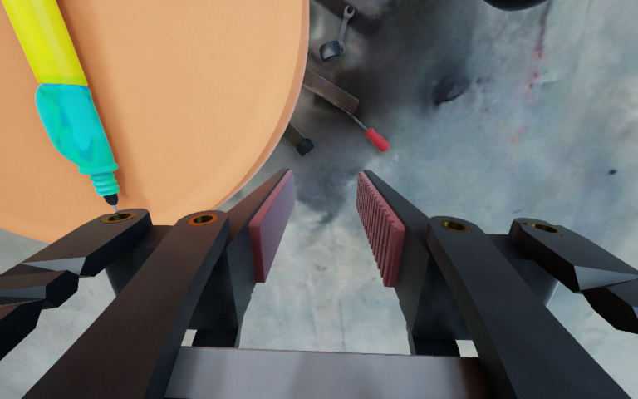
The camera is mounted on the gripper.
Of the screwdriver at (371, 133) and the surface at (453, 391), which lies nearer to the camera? Going with the surface at (453, 391).
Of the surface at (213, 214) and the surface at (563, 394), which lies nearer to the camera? Going with the surface at (563, 394).
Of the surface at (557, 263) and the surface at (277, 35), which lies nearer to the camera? Going with the surface at (557, 263).
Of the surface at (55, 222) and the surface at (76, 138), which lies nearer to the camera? Going with the surface at (76, 138).
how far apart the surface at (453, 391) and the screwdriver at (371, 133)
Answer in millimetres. It's about 561mm.
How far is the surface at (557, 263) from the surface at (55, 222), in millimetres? I get 254mm.
